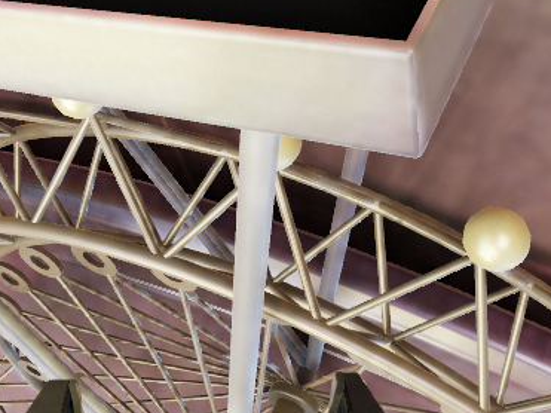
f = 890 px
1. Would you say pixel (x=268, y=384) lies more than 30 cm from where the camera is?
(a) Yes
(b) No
(a)
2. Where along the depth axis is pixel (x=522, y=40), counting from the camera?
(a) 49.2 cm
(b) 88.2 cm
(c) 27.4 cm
(c)
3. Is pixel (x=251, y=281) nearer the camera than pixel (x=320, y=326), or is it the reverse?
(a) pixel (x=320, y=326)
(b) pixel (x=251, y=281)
(b)
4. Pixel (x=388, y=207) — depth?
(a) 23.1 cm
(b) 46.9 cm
(a)
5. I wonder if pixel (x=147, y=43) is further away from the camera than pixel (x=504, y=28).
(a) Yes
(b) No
(b)
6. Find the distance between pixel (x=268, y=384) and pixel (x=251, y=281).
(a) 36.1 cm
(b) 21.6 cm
(b)
